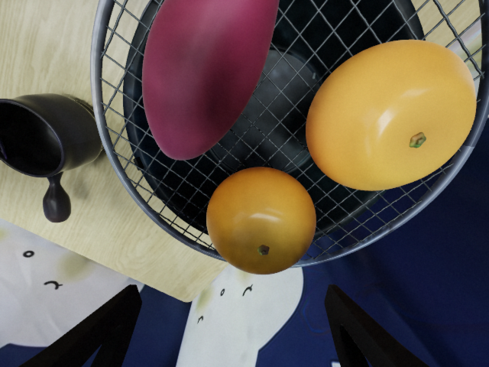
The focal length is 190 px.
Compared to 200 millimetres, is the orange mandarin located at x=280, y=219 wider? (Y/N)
N.
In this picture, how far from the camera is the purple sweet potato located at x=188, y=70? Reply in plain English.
Looks like 80 millimetres.
